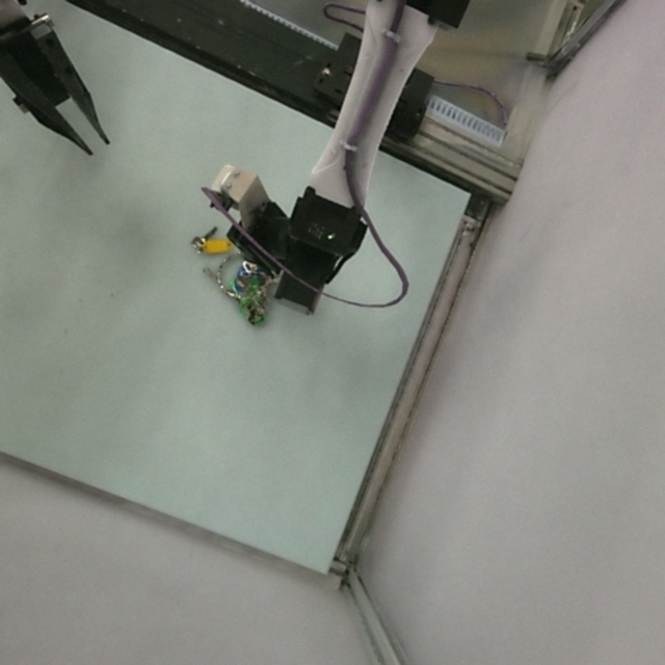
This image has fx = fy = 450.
the metal keyring @ [275, 280] distance from lens (centimeters):
74.2
pixel [246, 271] depth (from camera) (centimeters):
73.2
camera depth of pixel [241, 396] (centimeters):
71.8
pixel [319, 310] camera distance (centimeters):
75.6
